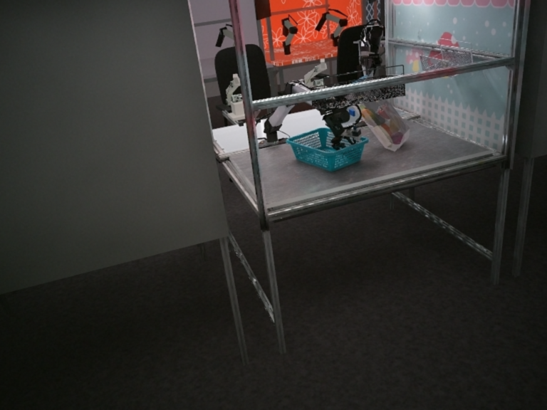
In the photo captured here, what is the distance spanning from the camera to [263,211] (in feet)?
6.45

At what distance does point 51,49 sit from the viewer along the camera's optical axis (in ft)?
4.90

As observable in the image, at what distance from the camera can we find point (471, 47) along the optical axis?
2266 mm

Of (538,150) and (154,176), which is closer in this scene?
(154,176)

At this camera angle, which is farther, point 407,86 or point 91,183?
point 407,86

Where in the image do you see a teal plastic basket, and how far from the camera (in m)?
(328,157), 2.189 m

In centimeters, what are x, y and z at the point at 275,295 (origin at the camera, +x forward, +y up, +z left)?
(214.3, -40.1, -1.1)

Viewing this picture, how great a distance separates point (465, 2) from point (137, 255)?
6.282 feet

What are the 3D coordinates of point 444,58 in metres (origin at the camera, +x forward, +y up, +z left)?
(2.502, 0.760, -0.890)

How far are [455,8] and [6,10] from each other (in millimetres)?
1989

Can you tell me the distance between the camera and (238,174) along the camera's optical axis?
240.9 centimetres

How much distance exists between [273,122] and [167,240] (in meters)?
1.01

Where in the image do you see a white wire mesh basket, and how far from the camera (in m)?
(433, 59), 2.371 m

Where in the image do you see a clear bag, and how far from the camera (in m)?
(394,131), 2.363 m

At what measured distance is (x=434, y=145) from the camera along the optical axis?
239.2 centimetres

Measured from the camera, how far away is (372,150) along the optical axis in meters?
2.43

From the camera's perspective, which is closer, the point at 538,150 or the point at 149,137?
the point at 149,137

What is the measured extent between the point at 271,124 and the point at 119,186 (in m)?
1.09

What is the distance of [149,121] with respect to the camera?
166.9 cm

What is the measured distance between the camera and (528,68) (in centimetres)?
216.8
